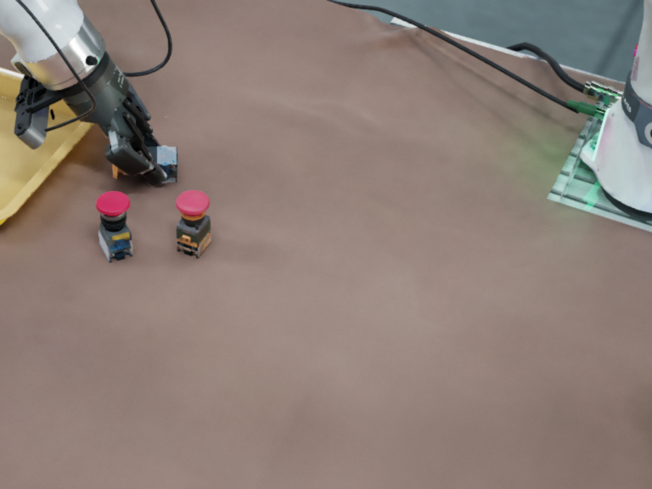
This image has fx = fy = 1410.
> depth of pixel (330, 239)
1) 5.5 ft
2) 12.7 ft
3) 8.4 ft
1)
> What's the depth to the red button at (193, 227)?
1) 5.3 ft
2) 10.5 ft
1)
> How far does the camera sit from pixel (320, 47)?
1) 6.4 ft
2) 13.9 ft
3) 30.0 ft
1)
